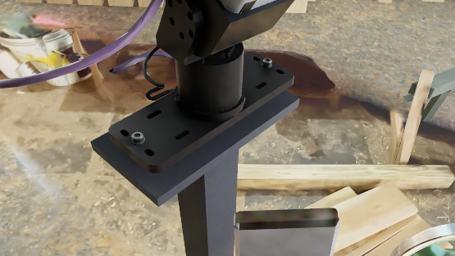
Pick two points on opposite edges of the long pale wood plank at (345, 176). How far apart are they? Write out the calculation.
Real span ≈ 9.1 cm
Opposite edges: (345, 165), (345, 187)
Apparent span = 187 − 165 = 22 px
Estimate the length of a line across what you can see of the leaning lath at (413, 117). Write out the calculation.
Real span ≈ 38.9 cm
Opposite edges: (400, 164), (428, 70)
Apparent span = √((428 − 400)² + (164 − 70)²) = 98 px
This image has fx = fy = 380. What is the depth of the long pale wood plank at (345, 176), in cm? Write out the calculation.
Depth = focal length × real span ÷ apparent span = 380 × 9.1 ÷ 22 = 157.2 cm
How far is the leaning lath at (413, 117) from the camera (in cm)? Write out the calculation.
Depth = focal length × real span ÷ apparent span = 380 × 38.9 ÷ 98 = 150.8 cm
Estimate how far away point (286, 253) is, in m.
0.079
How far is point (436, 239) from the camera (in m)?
0.564
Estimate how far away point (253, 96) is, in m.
0.394
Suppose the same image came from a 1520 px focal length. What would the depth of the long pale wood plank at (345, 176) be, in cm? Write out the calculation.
Depth = focal length × real span ÷ apparent span = 1520 × 9.1 ÷ 22 = 628.7 cm
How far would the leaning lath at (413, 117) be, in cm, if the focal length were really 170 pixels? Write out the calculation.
Depth = focal length × real span ÷ apparent span = 170 × 38.9 ÷ 98 = 67.5 cm
